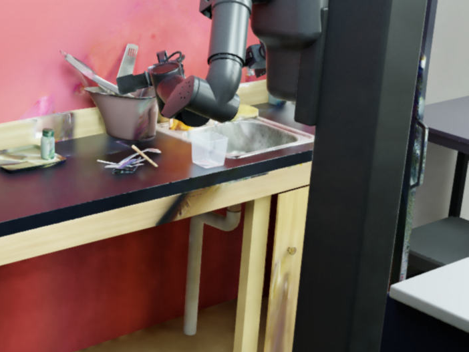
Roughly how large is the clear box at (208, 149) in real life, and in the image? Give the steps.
Physical span ≈ 9.6 cm
Endpoints: (191, 149), (226, 149)
Apparent span = 226 - 191 = 35 px
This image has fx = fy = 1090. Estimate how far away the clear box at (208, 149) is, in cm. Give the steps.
Distance from the camera = focal length · physical span / apparent span = 1090 · 9.6 / 35 = 299.0 cm
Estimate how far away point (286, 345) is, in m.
3.410
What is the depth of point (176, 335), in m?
3.671
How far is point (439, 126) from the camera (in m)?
3.985
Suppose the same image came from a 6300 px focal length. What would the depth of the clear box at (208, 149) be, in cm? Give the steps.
Distance from the camera = focal length · physical span / apparent span = 6300 · 9.6 / 35 = 1728.0 cm
